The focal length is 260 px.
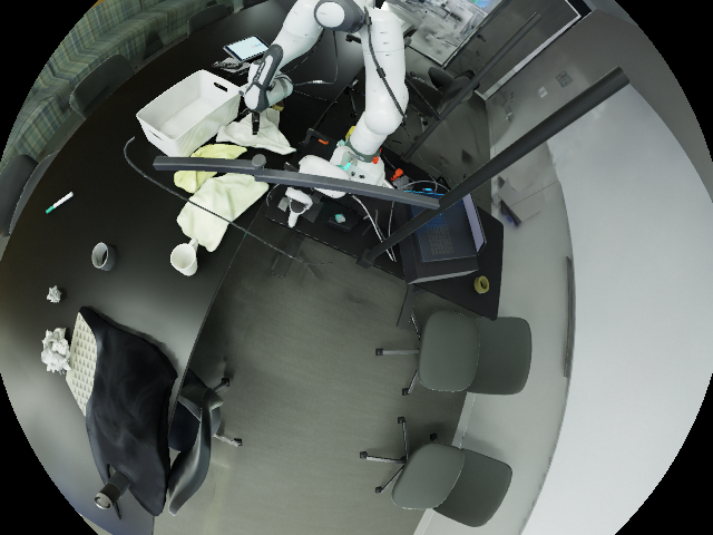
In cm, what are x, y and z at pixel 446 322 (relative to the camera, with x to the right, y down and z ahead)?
(52.5, 32.3, 141.4)

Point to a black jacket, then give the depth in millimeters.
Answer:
[114, 414], 461 millimeters

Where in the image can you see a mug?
(181, 262)

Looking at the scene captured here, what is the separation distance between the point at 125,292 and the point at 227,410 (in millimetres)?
956

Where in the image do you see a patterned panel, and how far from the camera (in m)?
[81,349], 0.483 m

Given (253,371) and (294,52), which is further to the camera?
(253,371)

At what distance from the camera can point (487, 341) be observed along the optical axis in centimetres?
145.5

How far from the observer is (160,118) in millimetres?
765

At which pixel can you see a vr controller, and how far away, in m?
(298,196), 0.753 m

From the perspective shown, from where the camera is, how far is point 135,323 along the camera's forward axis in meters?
0.63

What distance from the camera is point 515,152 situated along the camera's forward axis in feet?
1.17

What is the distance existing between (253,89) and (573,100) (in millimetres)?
806

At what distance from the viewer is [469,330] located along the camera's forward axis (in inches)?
57.83

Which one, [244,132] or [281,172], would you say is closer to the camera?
[281,172]

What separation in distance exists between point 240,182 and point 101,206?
62.3cm

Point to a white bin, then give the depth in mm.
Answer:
[171, 116], 817 mm

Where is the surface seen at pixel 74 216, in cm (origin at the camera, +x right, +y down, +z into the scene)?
(-116.2, -20.8, 57.1)

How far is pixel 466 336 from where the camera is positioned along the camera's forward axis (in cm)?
144.6

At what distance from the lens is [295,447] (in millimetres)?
1298

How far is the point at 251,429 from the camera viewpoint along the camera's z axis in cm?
123.4

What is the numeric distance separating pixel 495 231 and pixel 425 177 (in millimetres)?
526

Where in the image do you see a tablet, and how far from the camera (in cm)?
(246,49), 101.6 cm

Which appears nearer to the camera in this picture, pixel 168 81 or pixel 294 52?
pixel 294 52
